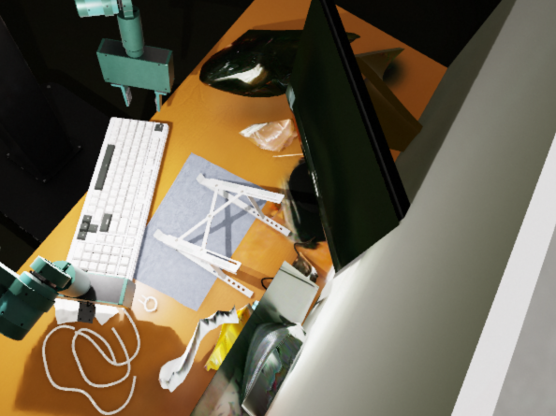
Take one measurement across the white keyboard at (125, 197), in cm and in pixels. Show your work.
Actual size ≈ 14.8 cm
Edge pixels: (89, 188), (150, 203)
Size in pixels = √((150 - 89)² + (203 - 188)²) = 63 px
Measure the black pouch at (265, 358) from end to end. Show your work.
Actual size ≈ 16.2 cm
Edge pixels: (241, 409), (284, 322)
Size in pixels = √((284 - 241)² + (409 - 322)²) = 97 px
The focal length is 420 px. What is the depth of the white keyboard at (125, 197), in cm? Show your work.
Distance from the camera = focal length × actual size / size in pixels = 420 × 14.8 / 63 = 98.7 cm
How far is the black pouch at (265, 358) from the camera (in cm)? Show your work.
Distance from the camera = focal length × actual size / size in pixels = 420 × 16.2 / 97 = 70.1 cm
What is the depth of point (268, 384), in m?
0.701
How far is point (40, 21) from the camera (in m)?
2.114
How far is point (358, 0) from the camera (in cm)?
240.3
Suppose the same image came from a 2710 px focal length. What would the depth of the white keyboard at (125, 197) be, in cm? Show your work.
Distance from the camera = focal length × actual size / size in pixels = 2710 × 14.8 / 63 = 636.6 cm
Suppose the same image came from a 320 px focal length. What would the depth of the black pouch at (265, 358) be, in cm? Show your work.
Distance from the camera = focal length × actual size / size in pixels = 320 × 16.2 / 97 = 53.4 cm
